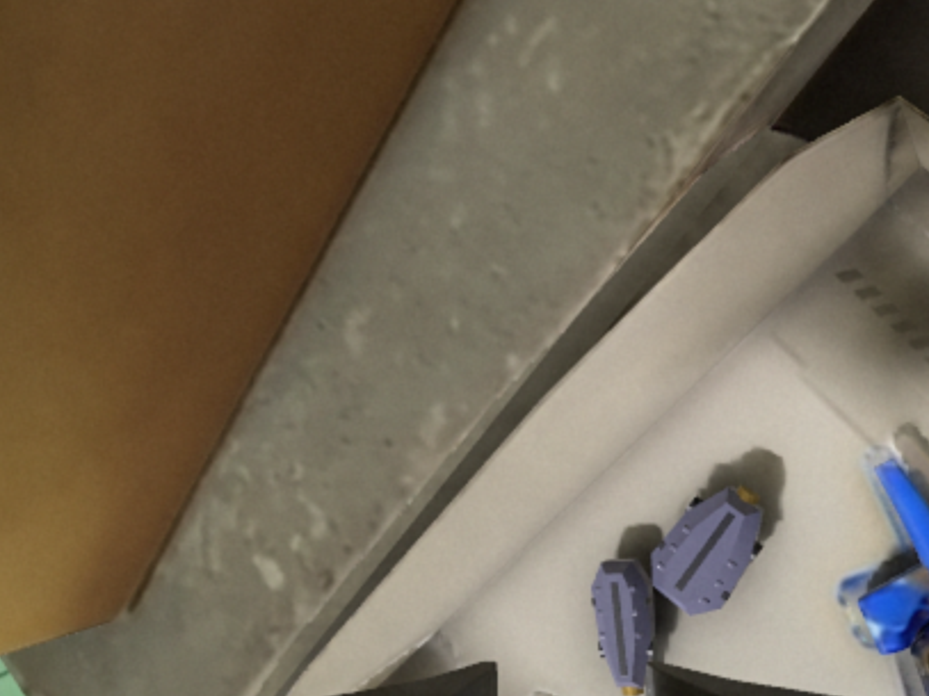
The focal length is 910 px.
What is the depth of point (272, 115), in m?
0.17
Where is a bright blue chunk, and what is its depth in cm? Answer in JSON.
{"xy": [905, 610], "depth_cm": 17.4}
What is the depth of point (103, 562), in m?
0.21
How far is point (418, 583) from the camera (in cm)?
18.7
